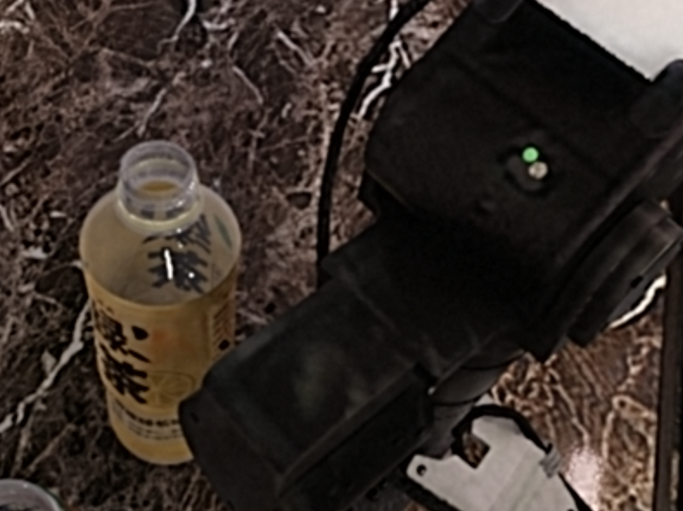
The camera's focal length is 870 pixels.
(1) The yellow tea bottle at (182, 311): less than 80 cm from camera? Write 1 for yes and 0 for no.
Solution: 1
(2) Does the surface at (651, 209) sit beyond the 10 cm mark from the camera? Write 1 for yes and 0 for no.
Solution: 1
(3) Determine whether the surface at (236, 52) is located at a distance greater than 40 cm from the camera. Write 1 for yes and 0 for no.
Solution: 1
(4) What's the straight distance from the surface at (614, 121) over to the yellow tea bottle at (182, 311), in cm? Roughly is fine.
Solution: 18 cm
